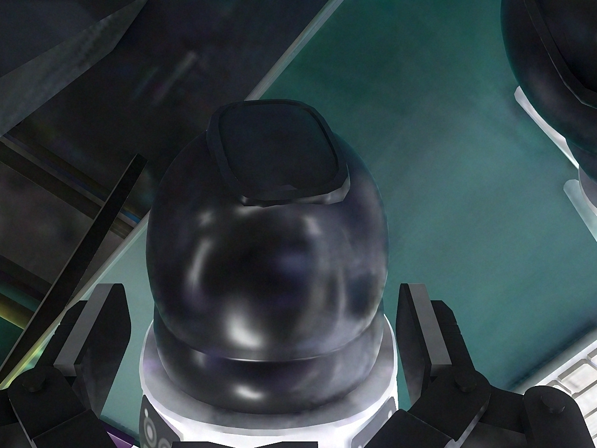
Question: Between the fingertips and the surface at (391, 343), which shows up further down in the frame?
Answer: the surface at (391, 343)

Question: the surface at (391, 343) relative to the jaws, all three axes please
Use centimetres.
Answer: 4.6 cm right / 3.3 cm down / 1.4 cm forward

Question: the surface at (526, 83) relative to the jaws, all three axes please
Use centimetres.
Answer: 7.7 cm right / 6.5 cm up / 1.5 cm forward

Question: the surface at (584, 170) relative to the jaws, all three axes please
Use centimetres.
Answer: 10.4 cm right / 3.6 cm up / 1.9 cm forward

